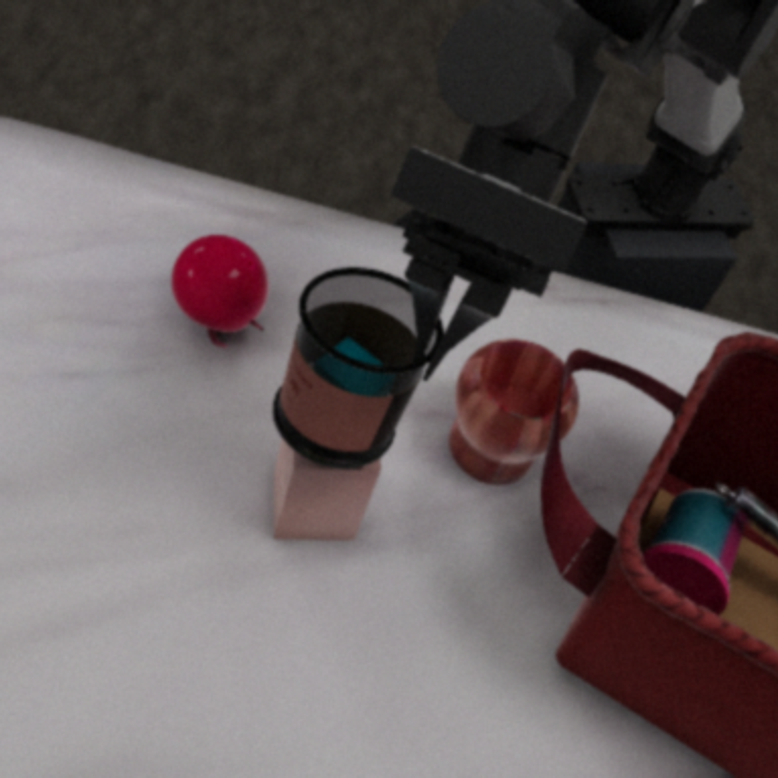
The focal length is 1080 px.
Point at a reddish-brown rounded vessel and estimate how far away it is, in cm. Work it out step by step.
Position in the image: (521, 404)
Endpoints: (486, 483), (518, 338)
Size in pixels = √((518 - 486)² + (483 - 338)²) = 148 px
Physical size ≈ 12.1 cm
Distance from the camera = focal length · physical size / size in pixels = 1080 · 12.1 / 148 = 88.3 cm
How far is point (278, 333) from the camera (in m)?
0.928
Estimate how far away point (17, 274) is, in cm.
90.5
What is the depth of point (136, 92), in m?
2.165
